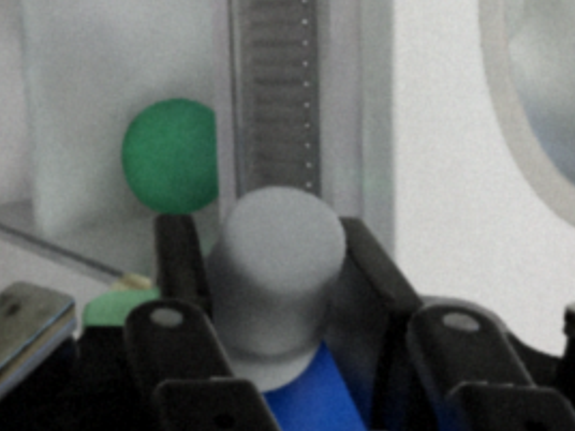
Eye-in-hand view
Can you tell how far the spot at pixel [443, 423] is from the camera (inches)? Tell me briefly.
Relative to the camera, the spot at pixel [443, 423] sits at a depth of 4.5 in.

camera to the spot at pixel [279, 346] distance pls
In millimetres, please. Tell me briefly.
In this image, the depth of the spot at pixel [279, 346] is roughly 158 mm.

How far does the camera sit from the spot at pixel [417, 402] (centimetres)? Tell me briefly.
In this image, the depth of the spot at pixel [417, 402] is roughly 13.4 cm.

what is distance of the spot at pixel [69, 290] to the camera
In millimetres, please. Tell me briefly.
The camera is separated from the spot at pixel [69, 290] by 444 mm.

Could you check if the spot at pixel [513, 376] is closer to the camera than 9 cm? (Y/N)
N

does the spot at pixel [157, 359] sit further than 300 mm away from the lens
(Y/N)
N

